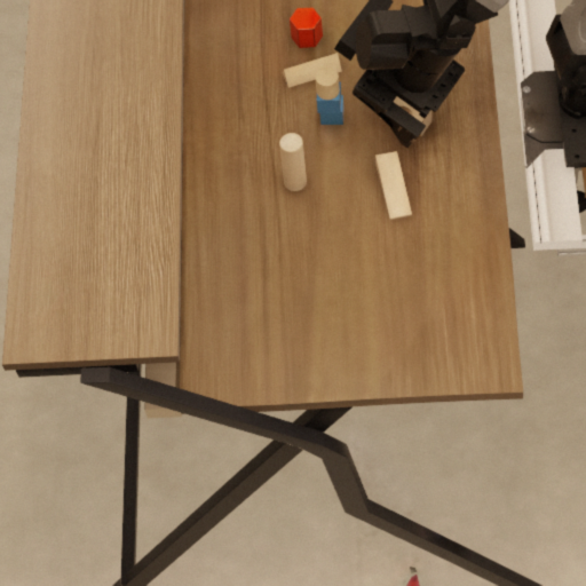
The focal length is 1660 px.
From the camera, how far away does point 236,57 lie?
2253mm

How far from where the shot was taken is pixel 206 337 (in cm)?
204.2

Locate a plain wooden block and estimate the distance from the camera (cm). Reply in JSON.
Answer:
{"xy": [396, 195], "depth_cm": 211.6}

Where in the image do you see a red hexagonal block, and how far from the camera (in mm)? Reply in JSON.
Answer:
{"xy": [300, 26], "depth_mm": 2221}

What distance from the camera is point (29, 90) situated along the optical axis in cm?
208.1

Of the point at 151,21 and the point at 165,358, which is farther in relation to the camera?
the point at 151,21

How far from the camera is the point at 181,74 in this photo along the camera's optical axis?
2.078 m

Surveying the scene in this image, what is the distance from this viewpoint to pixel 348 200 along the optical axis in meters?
2.127

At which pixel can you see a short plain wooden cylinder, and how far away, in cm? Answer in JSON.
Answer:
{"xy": [330, 77], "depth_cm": 211.7}

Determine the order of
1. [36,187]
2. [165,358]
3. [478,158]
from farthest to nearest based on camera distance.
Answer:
[478,158] → [36,187] → [165,358]

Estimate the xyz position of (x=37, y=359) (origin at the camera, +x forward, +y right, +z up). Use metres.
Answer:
(1.890, -0.291, -0.076)

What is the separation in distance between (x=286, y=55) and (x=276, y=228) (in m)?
0.275

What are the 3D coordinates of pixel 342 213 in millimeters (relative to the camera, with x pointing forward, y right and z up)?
(2119, 63, 101)

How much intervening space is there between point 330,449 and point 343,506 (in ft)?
0.604

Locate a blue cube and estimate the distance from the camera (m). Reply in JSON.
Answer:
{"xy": [325, 108], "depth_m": 2.152}

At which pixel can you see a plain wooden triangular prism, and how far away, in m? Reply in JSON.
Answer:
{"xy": [297, 78], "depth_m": 2.219}

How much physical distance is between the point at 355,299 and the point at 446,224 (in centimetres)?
15.7

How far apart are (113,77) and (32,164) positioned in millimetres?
157

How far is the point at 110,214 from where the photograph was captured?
1981mm

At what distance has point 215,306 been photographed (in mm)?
2063

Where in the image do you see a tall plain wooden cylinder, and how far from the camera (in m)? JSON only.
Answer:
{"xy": [295, 175], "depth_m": 2.108}

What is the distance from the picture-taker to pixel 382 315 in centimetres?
204.1

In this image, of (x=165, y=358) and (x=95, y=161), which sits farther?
(x=95, y=161)
